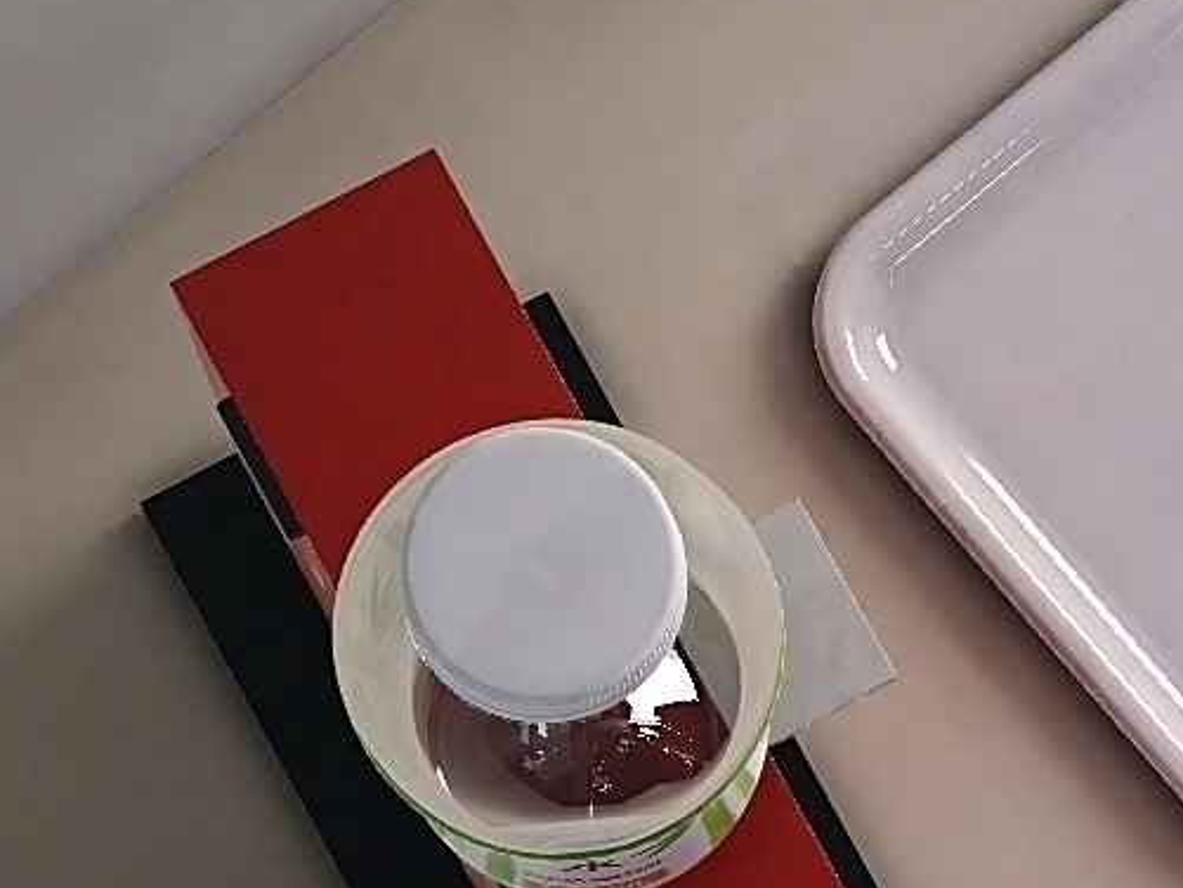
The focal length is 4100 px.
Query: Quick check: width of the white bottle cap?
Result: 4.0 centimetres
